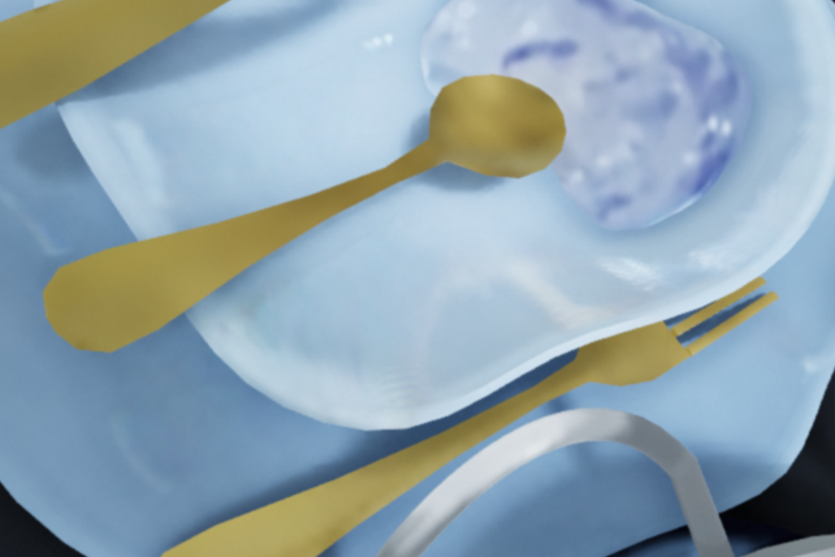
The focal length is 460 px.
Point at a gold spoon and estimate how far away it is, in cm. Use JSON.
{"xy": [167, 281], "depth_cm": 8.0}
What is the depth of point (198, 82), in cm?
11.4
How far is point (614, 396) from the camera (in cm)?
13.1
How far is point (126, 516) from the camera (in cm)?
10.2
